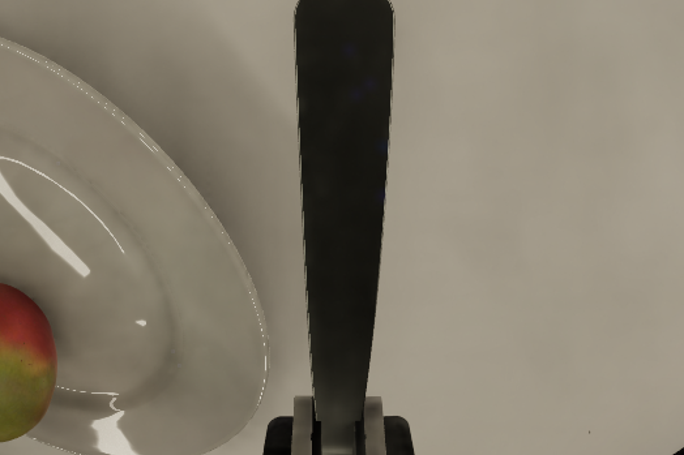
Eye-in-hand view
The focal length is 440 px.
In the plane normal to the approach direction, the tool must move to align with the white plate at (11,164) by 5 inches to the left and 2 inches up.
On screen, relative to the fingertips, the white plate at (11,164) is higher.
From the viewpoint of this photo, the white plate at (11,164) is 6 inches away.
